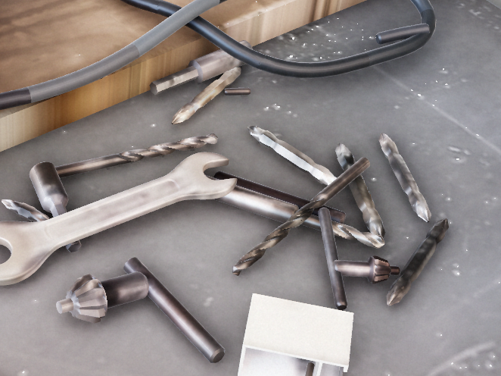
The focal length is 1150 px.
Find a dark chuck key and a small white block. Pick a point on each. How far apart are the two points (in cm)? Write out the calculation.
Dark chuck key: at (138, 278), depth ≈ 49.7 cm
Small white block: at (284, 344), depth ≈ 45.8 cm
Difference in the image plane ≈ 6.2 cm
Depth difference = 49.7 − 45.8 = 3.9 cm
Distance = √(difference in the image plane² + depth difference²) = √(6.2² + 3.9²) = 7.3 cm
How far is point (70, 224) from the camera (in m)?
0.524
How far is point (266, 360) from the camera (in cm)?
47.9
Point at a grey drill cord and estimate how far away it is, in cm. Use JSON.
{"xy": [40, 92], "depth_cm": 56.8}
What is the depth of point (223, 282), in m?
0.515
